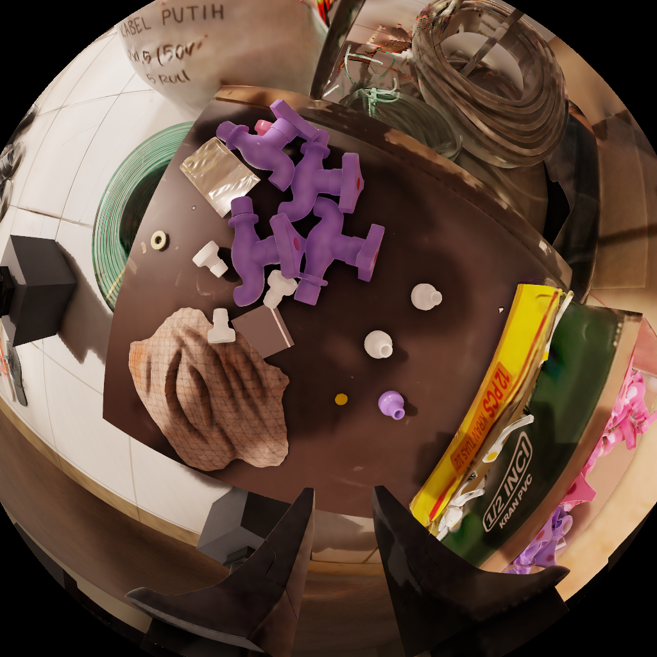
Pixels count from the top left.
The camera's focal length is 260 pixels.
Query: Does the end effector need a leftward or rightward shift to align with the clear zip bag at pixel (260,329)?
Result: Left.
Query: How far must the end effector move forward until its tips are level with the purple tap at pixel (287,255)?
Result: 106 millimeters.
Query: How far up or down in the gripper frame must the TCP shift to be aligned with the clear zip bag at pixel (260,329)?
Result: Up by 45 millimeters.
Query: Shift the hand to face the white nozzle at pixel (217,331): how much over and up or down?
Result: Left by 98 millimeters and up by 48 millimeters.
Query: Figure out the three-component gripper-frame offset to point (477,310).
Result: Right by 152 millimeters, up by 62 millimeters and forward by 161 millimeters.
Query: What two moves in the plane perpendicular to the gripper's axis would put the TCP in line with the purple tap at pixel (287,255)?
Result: Left by 36 millimeters and up by 106 millimeters.
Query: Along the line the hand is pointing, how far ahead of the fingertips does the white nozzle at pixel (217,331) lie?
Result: 117 millimeters.
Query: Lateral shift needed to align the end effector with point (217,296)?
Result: Left by 107 millimeters.
